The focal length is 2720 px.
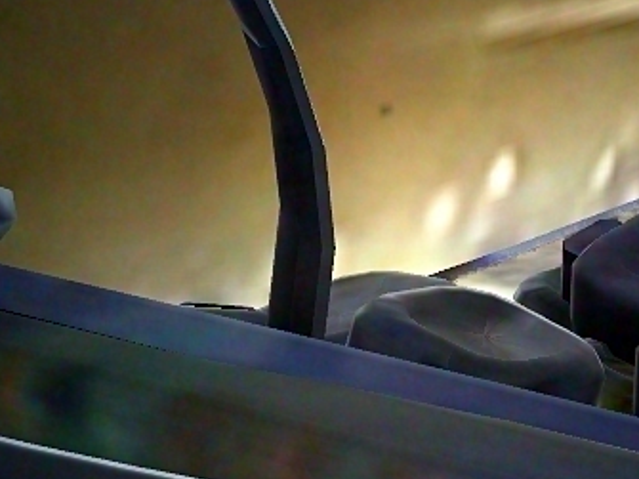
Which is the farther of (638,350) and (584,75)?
(584,75)

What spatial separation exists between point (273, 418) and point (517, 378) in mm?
158

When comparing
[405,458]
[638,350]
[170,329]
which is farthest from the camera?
[638,350]

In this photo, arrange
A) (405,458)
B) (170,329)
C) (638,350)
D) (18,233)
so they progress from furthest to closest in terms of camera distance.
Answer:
(18,233), (638,350), (170,329), (405,458)

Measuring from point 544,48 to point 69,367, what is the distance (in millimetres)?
263

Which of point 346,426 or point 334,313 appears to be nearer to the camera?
point 346,426

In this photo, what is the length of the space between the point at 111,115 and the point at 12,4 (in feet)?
0.074

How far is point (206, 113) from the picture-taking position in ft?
1.274

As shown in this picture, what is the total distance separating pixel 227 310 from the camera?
1.215ft

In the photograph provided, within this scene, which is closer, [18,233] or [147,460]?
[147,460]

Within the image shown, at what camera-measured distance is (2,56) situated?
0.366 m

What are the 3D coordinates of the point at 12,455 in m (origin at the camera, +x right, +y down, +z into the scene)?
(-0.014, 0.010, 0.128)

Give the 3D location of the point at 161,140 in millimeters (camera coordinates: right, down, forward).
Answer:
(-22, -14, 384)

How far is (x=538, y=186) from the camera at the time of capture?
435mm

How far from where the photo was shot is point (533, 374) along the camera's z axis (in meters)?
0.322

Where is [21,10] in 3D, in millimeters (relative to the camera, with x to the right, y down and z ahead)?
(-40, -31, 367)

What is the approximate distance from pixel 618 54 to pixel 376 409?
0.281 meters

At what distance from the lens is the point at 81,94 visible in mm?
375

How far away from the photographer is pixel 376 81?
407mm

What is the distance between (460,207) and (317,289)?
0.232 metres

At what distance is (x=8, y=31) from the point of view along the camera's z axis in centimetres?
36.6

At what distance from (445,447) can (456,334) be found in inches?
6.79

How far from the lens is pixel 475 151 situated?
1.389 ft
